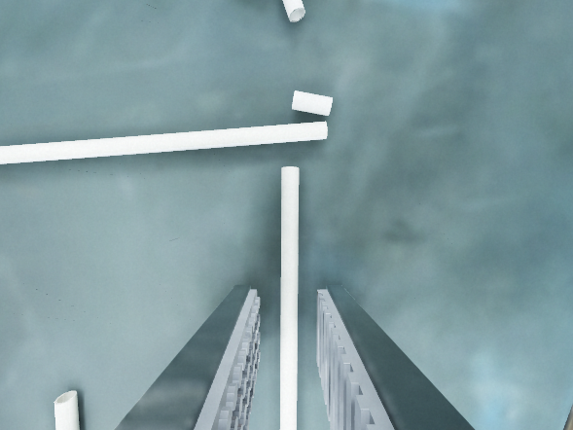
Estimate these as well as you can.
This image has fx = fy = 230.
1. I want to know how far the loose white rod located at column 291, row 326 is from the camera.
About 7.2 centimeters
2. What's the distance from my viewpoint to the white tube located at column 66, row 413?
About 7.4 centimeters
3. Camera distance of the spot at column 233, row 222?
About 7.6 centimeters
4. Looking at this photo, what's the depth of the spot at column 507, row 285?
About 7.8 centimeters
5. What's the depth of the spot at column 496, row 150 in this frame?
About 7.5 centimeters
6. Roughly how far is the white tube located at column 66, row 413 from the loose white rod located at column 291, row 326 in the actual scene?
About 7.6 centimeters
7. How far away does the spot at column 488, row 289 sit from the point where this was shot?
About 7.8 centimeters
